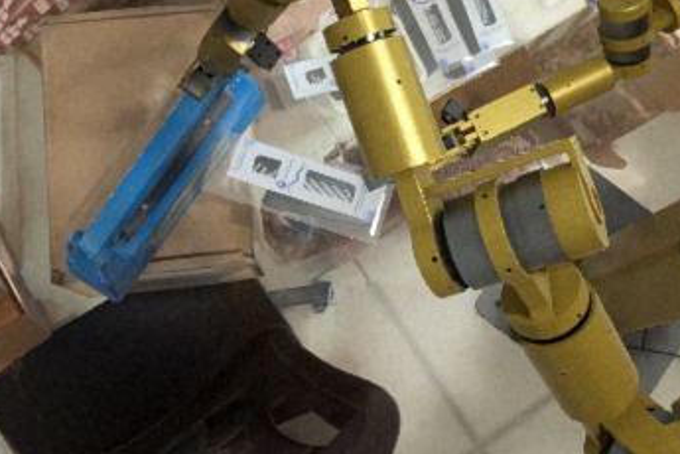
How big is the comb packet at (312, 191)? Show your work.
True size ≈ 22.1 cm
Edges: (210, 158), (385, 215)
Apparent size = √((385 − 210)² + (215 − 158)²) = 184 px
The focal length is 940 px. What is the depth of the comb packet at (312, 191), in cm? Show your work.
Depth = focal length × true size ÷ apparent size = 940 × 22.1 ÷ 184 = 112.9 cm
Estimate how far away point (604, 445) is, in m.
0.930
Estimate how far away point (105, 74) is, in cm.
127.2
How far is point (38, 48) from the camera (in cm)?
136.3
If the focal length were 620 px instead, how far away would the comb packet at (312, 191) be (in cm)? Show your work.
Depth = focal length × true size ÷ apparent size = 620 × 22.1 ÷ 184 = 74.5 cm
